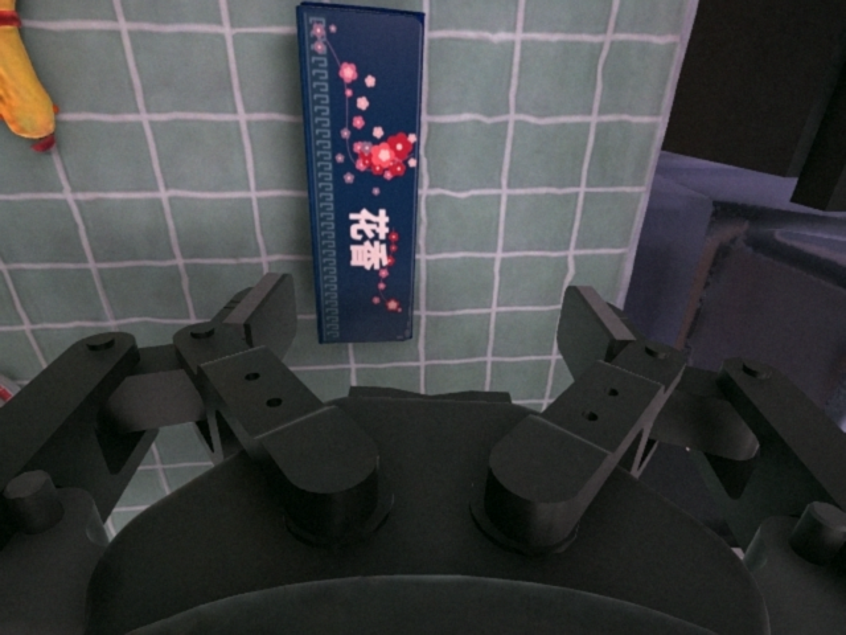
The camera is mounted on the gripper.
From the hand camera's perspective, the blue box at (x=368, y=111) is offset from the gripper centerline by 2.1 in up.
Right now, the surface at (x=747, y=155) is 11.7 in from the gripper tips.
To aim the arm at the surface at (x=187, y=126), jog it 5.0 in to the left and 1.8 in up.
